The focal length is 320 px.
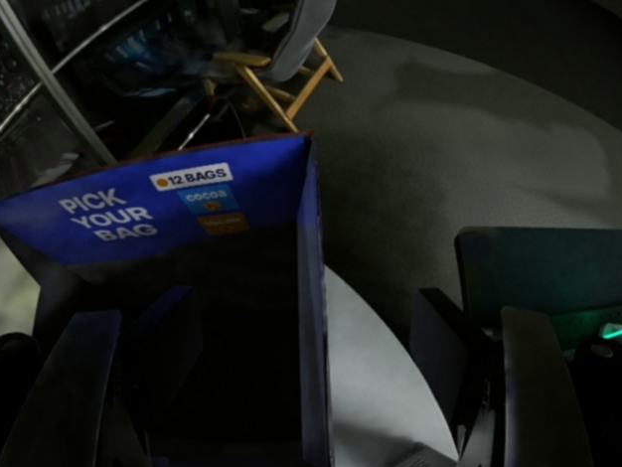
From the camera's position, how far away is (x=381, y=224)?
5.159 feet

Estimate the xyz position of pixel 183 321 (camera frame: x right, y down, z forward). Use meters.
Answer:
(-0.035, 0.024, 0.080)

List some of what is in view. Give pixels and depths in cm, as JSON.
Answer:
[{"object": "armchair", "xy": [312, 3], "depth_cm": 119.4}]

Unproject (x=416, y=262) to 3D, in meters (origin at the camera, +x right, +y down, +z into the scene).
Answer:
(0.504, 0.139, 1.462)

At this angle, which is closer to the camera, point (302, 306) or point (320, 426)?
point (320, 426)

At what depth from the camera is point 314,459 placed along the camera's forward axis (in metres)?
0.10

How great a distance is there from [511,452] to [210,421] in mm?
334

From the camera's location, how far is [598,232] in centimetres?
42.9

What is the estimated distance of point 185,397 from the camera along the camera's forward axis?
28.9 cm

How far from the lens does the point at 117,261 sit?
0.731ft

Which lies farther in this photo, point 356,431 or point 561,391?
point 356,431

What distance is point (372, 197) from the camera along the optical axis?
5.412ft

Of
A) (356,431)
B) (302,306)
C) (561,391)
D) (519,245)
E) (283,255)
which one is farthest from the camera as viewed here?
(519,245)

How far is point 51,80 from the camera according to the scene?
42.00 inches

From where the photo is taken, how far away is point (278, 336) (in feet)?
1.04

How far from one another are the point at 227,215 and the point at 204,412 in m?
0.23

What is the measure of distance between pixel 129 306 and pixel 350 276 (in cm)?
120.1

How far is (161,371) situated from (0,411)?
0.04 m
